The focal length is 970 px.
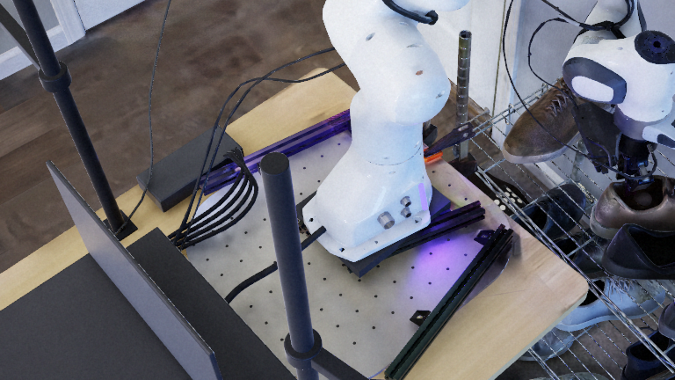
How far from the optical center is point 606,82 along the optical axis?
1.530 meters

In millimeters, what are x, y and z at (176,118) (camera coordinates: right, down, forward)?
(-465, -207, 2797)

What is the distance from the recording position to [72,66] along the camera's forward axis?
2.945 metres

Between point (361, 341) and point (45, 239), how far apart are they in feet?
4.397

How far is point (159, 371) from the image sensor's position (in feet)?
4.498

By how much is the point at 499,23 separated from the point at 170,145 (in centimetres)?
98.1

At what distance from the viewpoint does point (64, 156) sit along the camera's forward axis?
107.85 inches

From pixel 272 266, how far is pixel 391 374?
255 millimetres

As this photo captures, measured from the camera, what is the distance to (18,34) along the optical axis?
143.0cm

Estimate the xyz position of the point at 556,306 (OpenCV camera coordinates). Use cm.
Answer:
(34.8, 18.5, 154.0)

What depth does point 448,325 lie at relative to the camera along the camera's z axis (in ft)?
5.024

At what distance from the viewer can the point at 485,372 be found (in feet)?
4.852

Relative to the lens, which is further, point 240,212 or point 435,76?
point 240,212

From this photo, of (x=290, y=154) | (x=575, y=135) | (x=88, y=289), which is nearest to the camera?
(x=88, y=289)

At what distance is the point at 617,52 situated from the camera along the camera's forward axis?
4.975ft

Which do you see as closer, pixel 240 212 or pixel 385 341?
pixel 385 341

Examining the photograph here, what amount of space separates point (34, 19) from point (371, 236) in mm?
617
